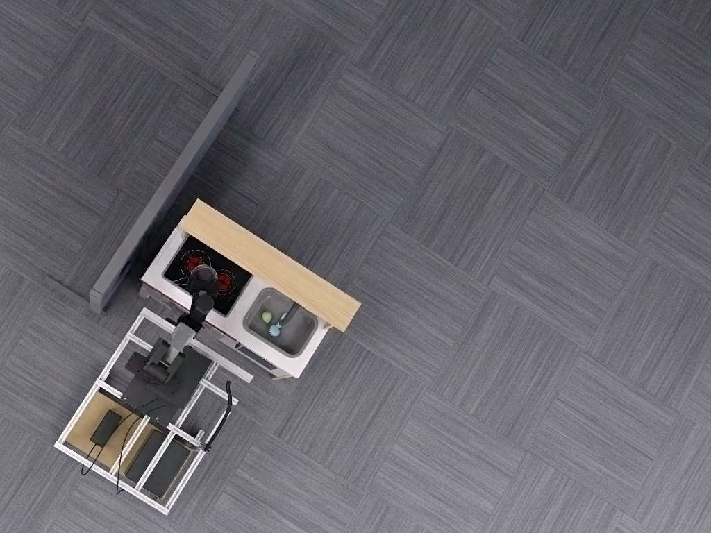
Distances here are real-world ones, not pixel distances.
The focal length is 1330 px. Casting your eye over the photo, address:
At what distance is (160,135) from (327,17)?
2.865 feet

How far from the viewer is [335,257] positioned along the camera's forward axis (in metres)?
5.499

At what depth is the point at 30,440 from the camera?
204.29 inches

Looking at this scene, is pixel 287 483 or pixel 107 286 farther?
pixel 287 483

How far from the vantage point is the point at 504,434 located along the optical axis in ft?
18.222

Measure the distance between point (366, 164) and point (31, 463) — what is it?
1.816 metres

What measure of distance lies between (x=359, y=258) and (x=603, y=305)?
108.5cm

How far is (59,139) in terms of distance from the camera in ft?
17.504

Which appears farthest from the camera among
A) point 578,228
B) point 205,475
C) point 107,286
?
point 578,228

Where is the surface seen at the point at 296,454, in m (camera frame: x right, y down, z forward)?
(-0.238, 0.764, 5.380)

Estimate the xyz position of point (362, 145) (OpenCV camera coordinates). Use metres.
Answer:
(0.031, -0.509, 5.573)

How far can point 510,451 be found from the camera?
18.214ft

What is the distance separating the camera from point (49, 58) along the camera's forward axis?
5.363m

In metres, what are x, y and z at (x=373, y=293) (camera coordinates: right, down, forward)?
(0.074, 0.114, 5.512)

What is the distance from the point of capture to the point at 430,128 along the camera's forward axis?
5637mm

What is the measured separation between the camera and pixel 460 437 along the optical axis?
18.101 feet

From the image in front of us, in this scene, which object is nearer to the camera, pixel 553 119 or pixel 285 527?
pixel 285 527

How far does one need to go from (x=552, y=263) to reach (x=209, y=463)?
167.8 centimetres

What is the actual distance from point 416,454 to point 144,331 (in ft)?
4.023

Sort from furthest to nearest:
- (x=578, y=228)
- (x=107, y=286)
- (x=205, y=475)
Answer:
(x=578, y=228) > (x=205, y=475) > (x=107, y=286)

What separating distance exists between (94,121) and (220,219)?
4.179 ft

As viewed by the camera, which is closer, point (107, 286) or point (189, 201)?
point (107, 286)

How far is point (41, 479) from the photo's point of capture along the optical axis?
5180mm
